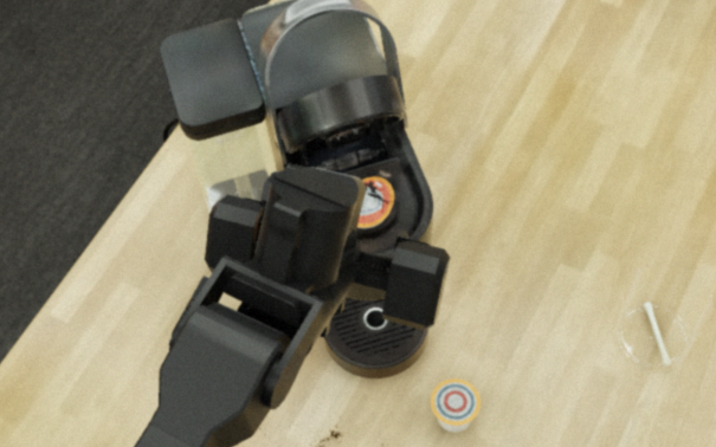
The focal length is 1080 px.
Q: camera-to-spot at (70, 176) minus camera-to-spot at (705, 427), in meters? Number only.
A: 1.05
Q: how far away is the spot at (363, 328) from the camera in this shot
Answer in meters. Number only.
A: 1.18
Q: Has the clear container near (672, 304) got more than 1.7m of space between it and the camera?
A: Nope
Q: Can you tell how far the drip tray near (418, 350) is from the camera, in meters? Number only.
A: 1.17
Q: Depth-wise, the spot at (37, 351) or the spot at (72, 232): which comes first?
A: spot at (37, 351)
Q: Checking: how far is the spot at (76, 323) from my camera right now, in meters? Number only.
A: 1.23
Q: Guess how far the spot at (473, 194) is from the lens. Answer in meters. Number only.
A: 1.30
